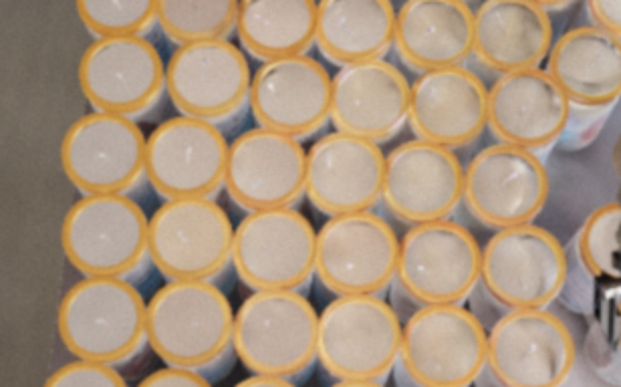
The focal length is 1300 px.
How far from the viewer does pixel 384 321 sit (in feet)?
3.486

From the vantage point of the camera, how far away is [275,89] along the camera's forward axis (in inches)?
43.80

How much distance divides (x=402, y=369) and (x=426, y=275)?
80mm

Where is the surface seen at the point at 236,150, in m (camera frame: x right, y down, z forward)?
(-0.061, -0.036, 1.075)

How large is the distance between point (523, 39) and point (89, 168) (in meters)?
0.389

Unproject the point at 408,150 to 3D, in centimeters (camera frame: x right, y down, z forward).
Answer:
(8.1, -3.6, 108.2)

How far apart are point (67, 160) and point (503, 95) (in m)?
0.371

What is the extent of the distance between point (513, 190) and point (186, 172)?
0.902 feet

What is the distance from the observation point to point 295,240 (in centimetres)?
108.3

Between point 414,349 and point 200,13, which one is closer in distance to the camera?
point 414,349

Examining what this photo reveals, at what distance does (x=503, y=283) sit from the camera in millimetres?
1074

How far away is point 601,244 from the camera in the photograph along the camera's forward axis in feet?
3.532

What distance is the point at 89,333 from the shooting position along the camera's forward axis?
3.475 ft

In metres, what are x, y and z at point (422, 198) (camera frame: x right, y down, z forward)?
(0.094, 0.004, 1.096)

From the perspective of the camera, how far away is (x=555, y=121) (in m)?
1.105

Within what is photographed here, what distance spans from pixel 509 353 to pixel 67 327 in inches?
14.00

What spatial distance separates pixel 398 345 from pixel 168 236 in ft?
0.693

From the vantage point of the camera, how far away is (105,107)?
1081mm

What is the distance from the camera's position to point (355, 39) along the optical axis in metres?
1.130
